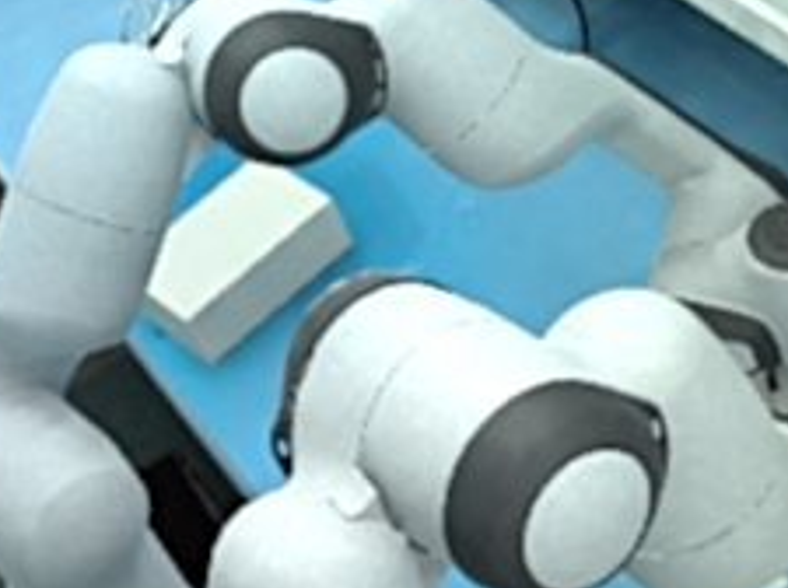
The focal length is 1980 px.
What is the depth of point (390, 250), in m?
2.088
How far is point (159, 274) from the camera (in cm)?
205.2
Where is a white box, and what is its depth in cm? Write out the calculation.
Pixel: (253, 257)
Opposite edges: (158, 325), (316, 189)
Apparent span = sqrt((316 - 158)**2 + (325 - 189)**2) = 208 px
Actual span ~ 21.8 cm
Distance = focal length * actual span / apparent span = 1980 * 21.8 / 208 = 207.5 cm
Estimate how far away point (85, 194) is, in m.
1.289
